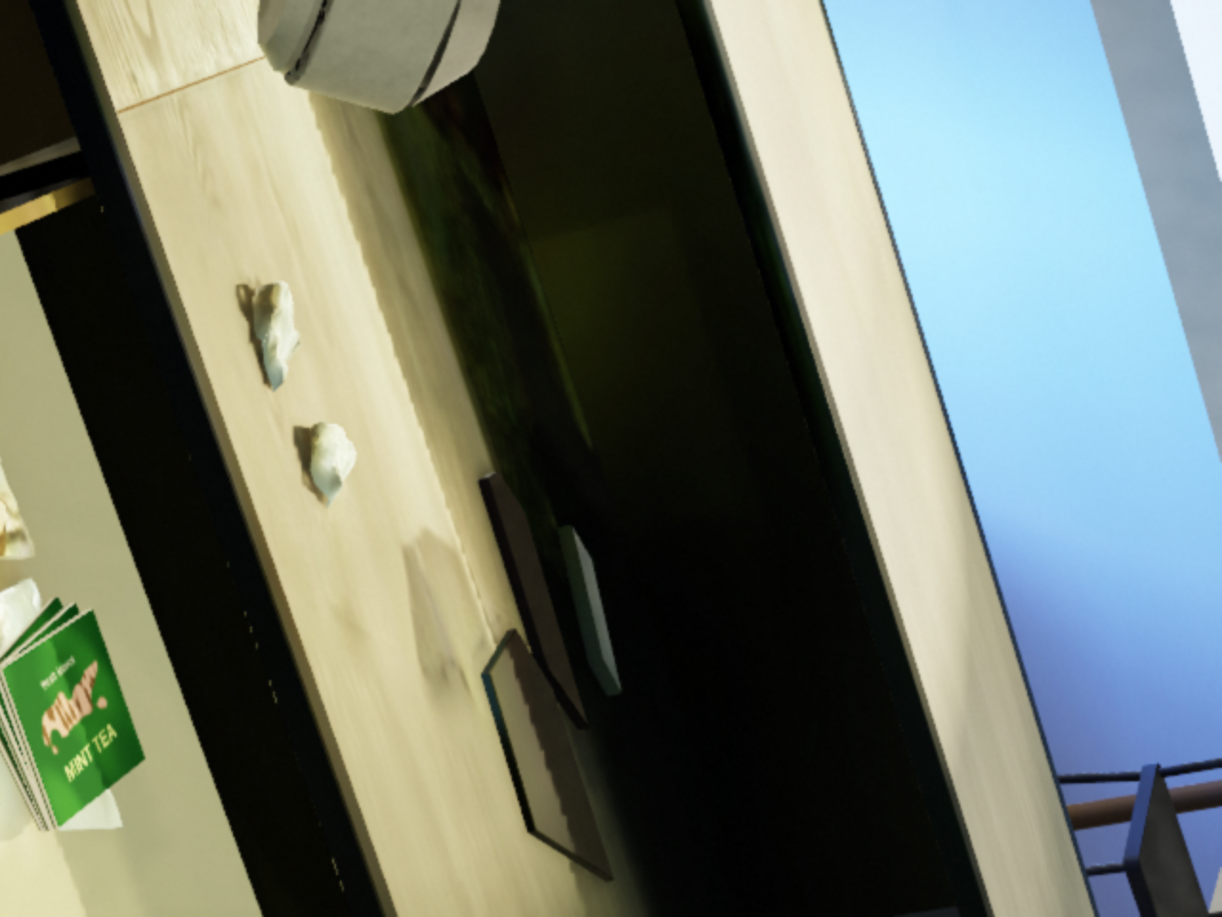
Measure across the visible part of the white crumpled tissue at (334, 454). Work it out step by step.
True size ≈ 5.4 cm
Edge pixels: (334, 424), (334, 500)
Size in pixels = 500 - 424 = 76 px
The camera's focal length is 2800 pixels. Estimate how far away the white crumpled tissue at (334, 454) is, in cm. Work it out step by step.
Distance = focal length · true size / size in pixels = 2800 · 5.4 / 76 = 198.9 cm
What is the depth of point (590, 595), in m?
2.34
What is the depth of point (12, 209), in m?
1.79
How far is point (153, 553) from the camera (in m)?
2.06
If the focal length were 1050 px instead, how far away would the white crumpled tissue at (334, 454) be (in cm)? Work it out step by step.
Distance = focal length · true size / size in pixels = 1050 · 5.4 / 76 = 74.6 cm
